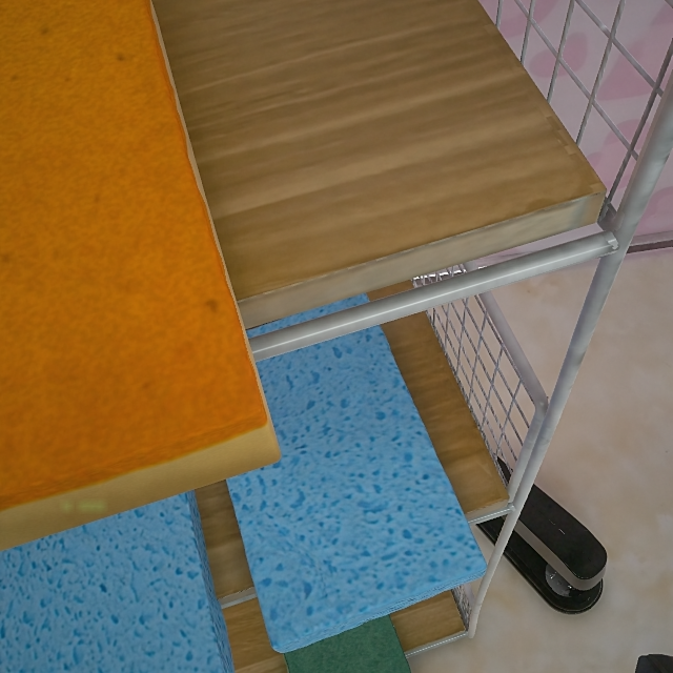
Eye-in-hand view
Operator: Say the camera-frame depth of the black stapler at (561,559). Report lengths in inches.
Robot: Approximately 17.4 in.
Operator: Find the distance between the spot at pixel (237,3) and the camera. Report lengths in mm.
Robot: I'd estimate 168 mm.
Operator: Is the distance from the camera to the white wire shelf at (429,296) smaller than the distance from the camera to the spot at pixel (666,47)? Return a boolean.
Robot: True
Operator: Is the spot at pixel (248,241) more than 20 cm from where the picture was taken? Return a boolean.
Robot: False
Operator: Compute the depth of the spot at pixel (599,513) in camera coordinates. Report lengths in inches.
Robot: The spot at pixel (599,513) sits about 20.2 in away.
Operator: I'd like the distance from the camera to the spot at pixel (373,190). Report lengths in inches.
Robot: Maybe 5.3 in.
